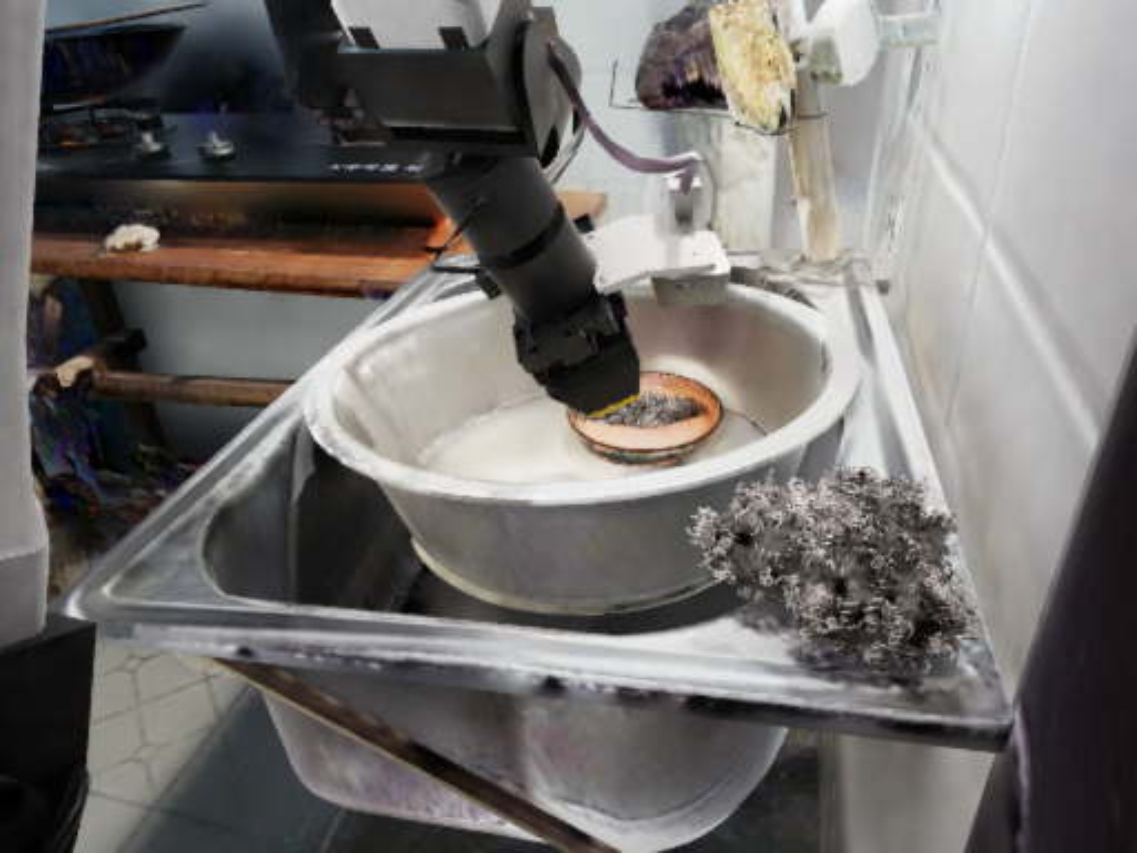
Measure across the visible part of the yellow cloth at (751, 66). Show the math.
Physical size: about 5.4 cm
Endpoints: (719, 73), (792, 58)
Apparent size = sqrt((792 - 719)^2 + (73 - 58)^2) = 75 px
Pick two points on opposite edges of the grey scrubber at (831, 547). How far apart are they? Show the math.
Physical size: about 7.2 cm
Endpoints: (828, 471), (837, 650)
Apparent size = sqrt((837 - 828)^2 + (650 - 471)^2) = 179 px
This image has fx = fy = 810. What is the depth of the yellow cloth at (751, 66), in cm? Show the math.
Distance from the camera = focal length * physical size / apparent size = 810 * 5.4 / 75 = 58.3 cm
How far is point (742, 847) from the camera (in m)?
1.05
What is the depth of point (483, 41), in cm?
32.1
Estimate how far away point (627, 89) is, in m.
1.12
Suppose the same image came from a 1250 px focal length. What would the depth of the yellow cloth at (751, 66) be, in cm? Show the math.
Distance from the camera = focal length * physical size / apparent size = 1250 * 5.4 / 75 = 90.0 cm
